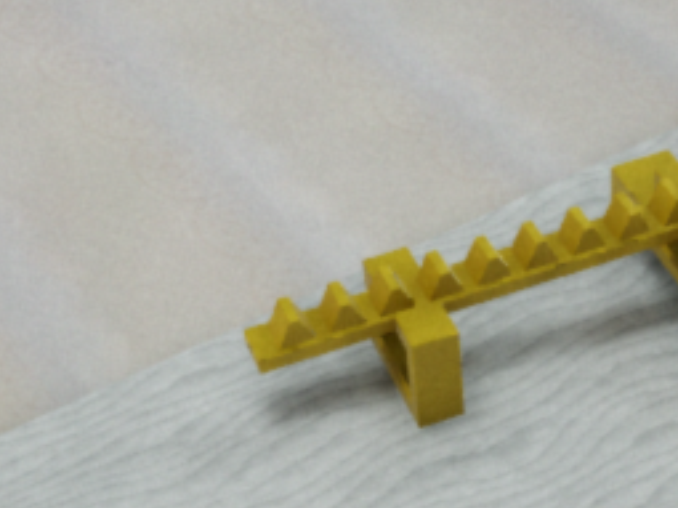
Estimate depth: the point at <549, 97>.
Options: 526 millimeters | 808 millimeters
526 millimeters
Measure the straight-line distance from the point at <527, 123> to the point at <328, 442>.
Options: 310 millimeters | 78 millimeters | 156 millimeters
156 millimeters
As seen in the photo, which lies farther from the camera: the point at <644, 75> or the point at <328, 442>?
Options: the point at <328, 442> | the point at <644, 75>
the point at <644, 75>
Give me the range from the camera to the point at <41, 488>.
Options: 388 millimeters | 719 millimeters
388 millimeters
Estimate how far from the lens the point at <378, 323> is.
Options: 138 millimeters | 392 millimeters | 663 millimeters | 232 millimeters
392 millimeters
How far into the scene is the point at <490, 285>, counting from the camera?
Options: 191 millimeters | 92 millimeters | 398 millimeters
398 millimeters
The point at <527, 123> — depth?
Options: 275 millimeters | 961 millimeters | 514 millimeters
514 millimeters
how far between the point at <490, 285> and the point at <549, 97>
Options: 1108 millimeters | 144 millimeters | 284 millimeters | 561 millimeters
144 millimeters
